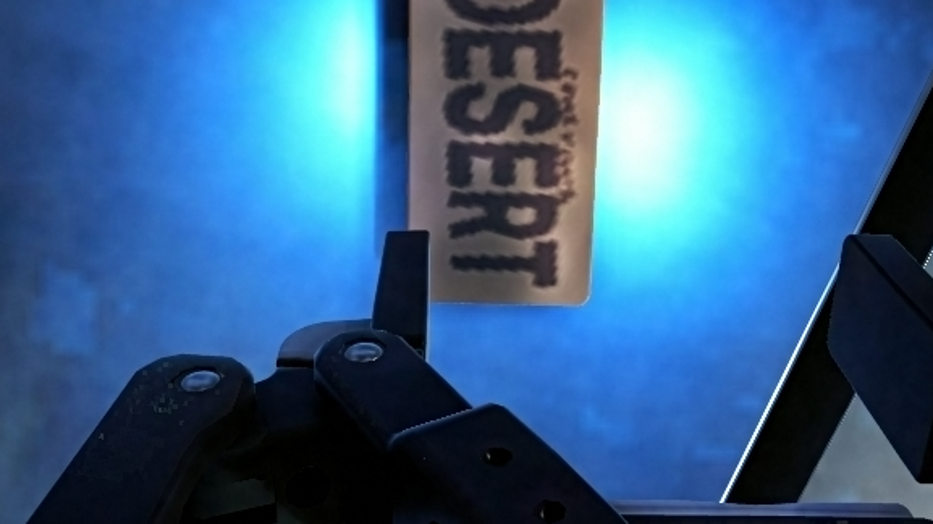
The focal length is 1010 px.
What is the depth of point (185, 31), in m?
0.223
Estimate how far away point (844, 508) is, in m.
0.098
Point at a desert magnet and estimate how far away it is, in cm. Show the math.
Location: (472, 167)
Opposite edges: (407, 113), (598, 118)
Apparent size = sqrt((598 - 407)^2 + (118 - 113)^2) = 191 px
Actual size ≈ 4.2 cm
Distance = focal length * actual size / apparent size = 1010 * 4.2 / 191 = 22.2 cm
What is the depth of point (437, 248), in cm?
23.6
